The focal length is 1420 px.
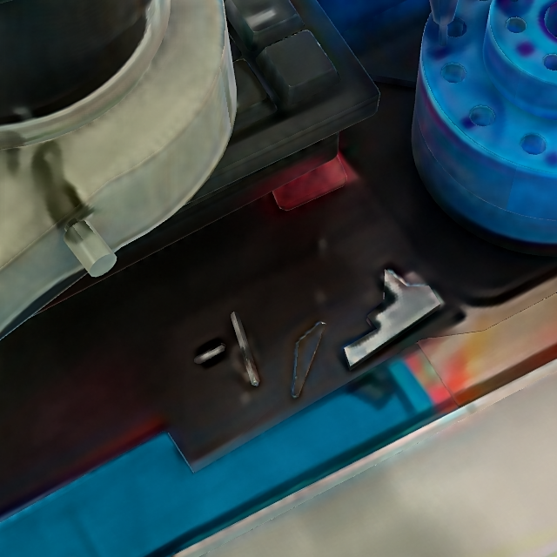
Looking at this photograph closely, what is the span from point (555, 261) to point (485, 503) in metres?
0.082

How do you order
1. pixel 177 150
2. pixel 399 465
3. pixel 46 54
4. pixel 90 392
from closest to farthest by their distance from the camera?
pixel 46 54 → pixel 177 150 → pixel 399 465 → pixel 90 392

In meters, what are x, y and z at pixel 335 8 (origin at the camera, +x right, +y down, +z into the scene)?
(0.017, -0.080, 0.423)

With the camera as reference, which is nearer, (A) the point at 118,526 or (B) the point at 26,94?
(B) the point at 26,94

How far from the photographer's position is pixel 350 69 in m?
0.372

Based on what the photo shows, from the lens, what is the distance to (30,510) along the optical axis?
36.3 cm

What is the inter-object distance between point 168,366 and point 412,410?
67 millimetres

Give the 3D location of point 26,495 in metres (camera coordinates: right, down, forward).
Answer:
(-0.065, 0.056, 0.367)

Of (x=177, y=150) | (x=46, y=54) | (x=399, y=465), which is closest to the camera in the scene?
(x=46, y=54)

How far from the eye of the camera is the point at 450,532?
0.348 m

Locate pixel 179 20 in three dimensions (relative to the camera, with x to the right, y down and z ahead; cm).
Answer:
(-2.1, -5.4, 29.7)

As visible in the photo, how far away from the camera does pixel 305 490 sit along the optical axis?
0.355 meters

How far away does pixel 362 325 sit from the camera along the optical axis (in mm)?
390

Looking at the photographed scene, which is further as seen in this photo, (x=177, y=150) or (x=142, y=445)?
(x=142, y=445)

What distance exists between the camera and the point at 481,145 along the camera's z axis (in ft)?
1.209

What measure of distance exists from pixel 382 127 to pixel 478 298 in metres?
0.063

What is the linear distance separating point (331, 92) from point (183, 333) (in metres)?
0.078

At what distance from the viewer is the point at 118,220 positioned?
0.953 ft

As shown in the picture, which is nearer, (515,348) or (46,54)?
(46,54)

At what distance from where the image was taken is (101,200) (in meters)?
0.279

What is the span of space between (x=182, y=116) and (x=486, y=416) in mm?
126

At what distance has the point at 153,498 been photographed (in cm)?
36.5

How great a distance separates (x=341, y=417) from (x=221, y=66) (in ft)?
0.388
